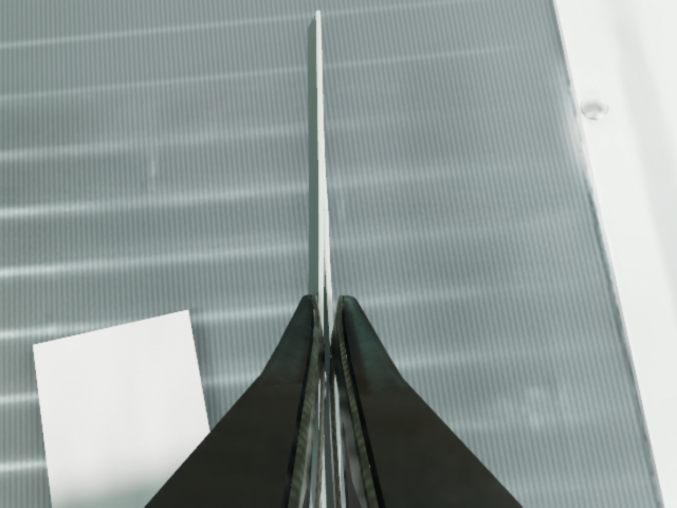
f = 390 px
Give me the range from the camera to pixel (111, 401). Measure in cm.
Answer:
Roughly 12.5 cm.
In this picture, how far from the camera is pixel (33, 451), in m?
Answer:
Roughly 0.126 m.
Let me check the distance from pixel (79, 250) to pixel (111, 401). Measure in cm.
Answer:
Roughly 5.5 cm.
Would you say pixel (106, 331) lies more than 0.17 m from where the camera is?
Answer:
No.
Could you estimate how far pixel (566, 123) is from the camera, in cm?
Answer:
Roughly 14.9 cm.
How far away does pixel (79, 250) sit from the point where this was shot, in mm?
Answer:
Roughly 135 mm.
